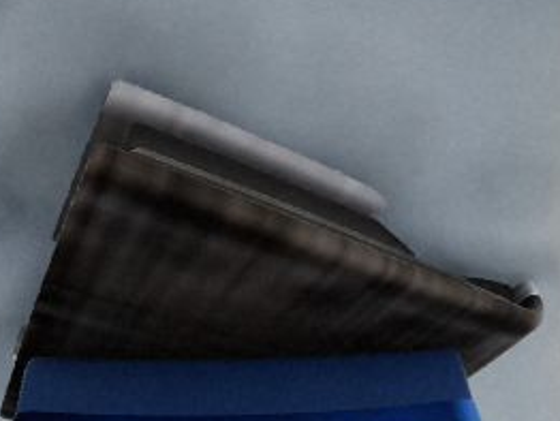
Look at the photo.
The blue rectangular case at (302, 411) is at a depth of 8.8 cm.
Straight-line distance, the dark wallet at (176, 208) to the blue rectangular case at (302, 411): 4.5 cm.
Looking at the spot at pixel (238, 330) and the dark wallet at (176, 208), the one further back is the spot at pixel (238, 330).
